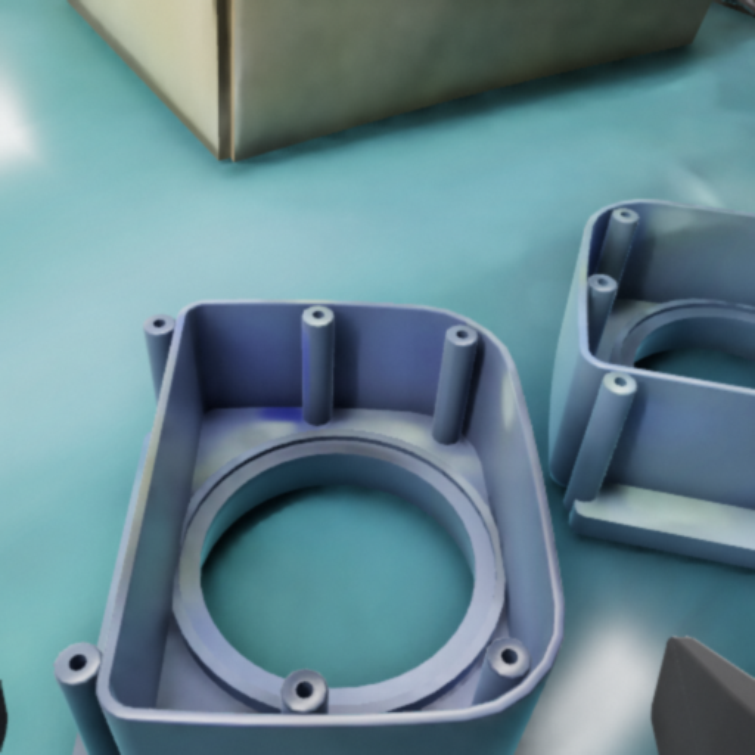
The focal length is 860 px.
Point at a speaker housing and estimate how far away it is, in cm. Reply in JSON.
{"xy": [323, 390], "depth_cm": 16.5}
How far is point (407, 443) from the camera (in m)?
0.164
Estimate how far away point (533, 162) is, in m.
0.270
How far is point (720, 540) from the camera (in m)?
0.160
